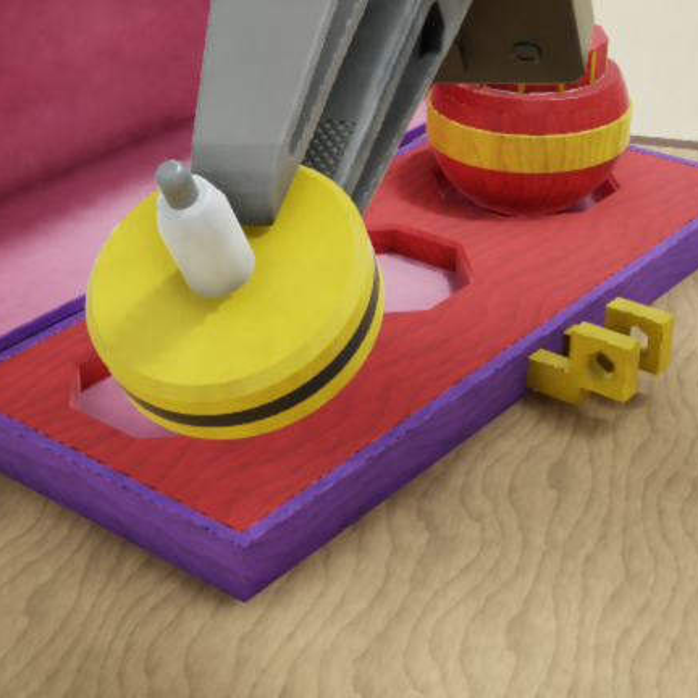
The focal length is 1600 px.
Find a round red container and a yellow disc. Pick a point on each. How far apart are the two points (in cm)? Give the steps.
Round red container: at (561, 154), depth ~ 48.6 cm
Yellow disc: at (172, 338), depth ~ 19.5 cm
Gap in the image plane ~ 12.5 cm
Depth gap = 48.6 - 19.5 = 29.1 cm
Straight-line distance = sqrt(gap in the image plane**2 + depth gap**2) = sqrt(12.5**2 + 29.1**2) = 31.7 cm
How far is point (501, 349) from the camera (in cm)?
42.7
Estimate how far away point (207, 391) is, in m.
0.19
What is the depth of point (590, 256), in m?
0.47
